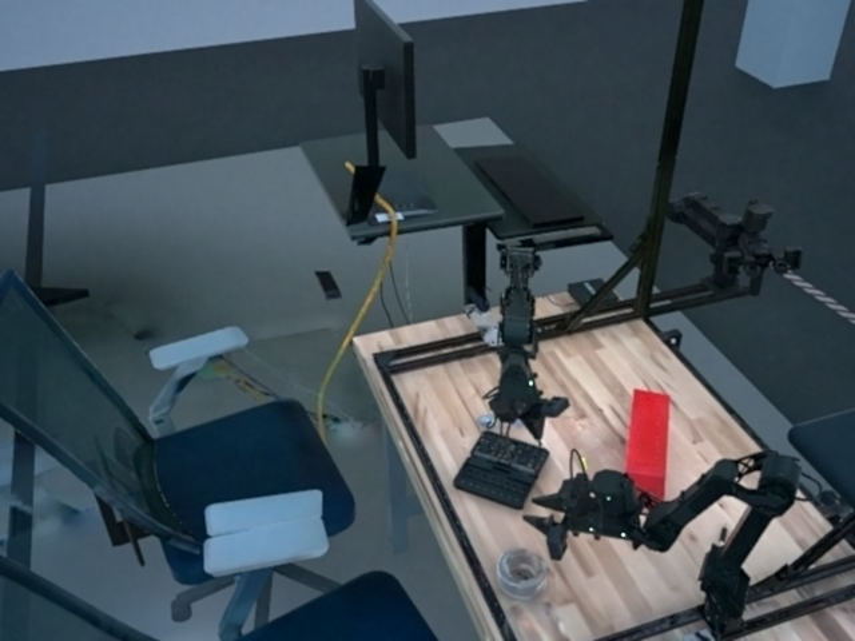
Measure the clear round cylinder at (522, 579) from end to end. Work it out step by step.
Physical size ≈ 10.4 cm
Edges: (522, 547), (522, 602)
Apparent size = 602 - 547 = 55 px
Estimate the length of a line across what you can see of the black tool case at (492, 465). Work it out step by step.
Physical size ≈ 16.3 cm
Edges: (466, 456), (535, 481)
Apparent size = √((535 - 466)² + (481 - 456)²) = 73 px
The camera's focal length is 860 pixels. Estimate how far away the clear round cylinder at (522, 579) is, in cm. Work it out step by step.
Depth = focal length × physical size / apparent size = 860 × 10.4 / 55 = 162.6 cm
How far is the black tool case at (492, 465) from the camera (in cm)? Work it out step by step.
Depth = focal length × physical size / apparent size = 860 × 16.3 / 73 = 192.0 cm
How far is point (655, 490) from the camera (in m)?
1.756
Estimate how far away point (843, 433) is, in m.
2.377
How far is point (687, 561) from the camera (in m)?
1.687
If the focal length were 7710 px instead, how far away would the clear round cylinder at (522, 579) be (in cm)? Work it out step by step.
Depth = focal length × physical size / apparent size = 7710 × 10.4 / 55 = 1457.9 cm
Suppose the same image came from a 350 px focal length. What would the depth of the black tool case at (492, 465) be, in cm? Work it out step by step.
Depth = focal length × physical size / apparent size = 350 × 16.3 / 73 = 78.2 cm
